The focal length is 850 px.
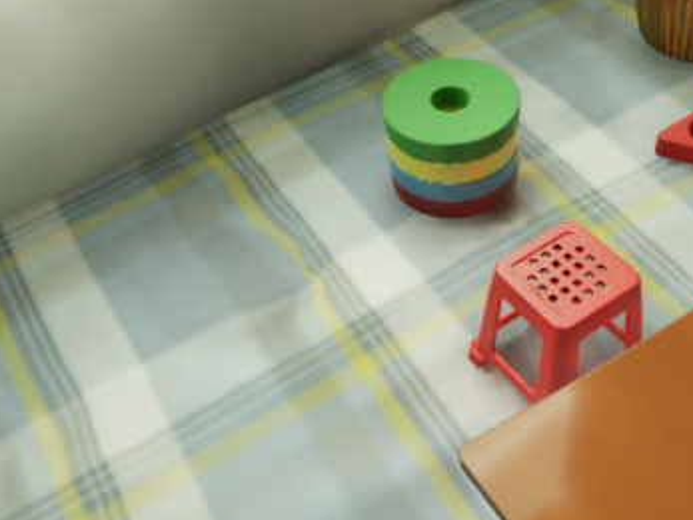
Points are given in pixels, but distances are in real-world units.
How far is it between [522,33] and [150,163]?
16.0 centimetres

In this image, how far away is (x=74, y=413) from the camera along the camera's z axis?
253 millimetres

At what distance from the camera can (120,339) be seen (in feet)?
0.882

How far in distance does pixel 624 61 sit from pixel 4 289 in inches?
9.59

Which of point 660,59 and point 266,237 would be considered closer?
point 266,237

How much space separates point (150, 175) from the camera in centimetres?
32.0

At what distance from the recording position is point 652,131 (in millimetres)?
302

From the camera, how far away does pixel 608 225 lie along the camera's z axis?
10.83 inches

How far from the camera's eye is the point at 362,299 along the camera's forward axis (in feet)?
0.881

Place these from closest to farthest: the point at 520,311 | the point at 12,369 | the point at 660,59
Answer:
the point at 520,311 → the point at 12,369 → the point at 660,59

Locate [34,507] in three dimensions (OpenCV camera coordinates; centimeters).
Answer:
(-8.4, 6.7, 23.3)

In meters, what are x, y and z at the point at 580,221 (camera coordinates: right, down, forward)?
(0.078, -0.013, 0.278)

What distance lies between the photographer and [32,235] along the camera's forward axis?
1.003ft

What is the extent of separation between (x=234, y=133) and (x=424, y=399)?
0.142m

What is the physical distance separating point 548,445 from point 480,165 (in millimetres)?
136

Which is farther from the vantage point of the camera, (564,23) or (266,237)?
(564,23)

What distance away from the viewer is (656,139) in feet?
0.983
